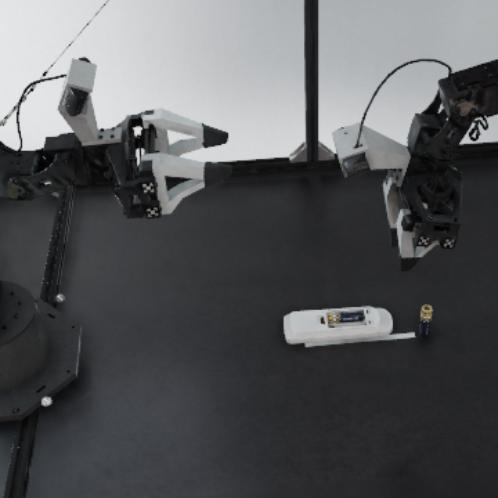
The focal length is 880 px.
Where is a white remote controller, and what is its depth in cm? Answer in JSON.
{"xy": [300, 328], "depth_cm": 116.8}
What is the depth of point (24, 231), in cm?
137.4
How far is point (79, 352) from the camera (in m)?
1.13
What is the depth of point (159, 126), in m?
0.97
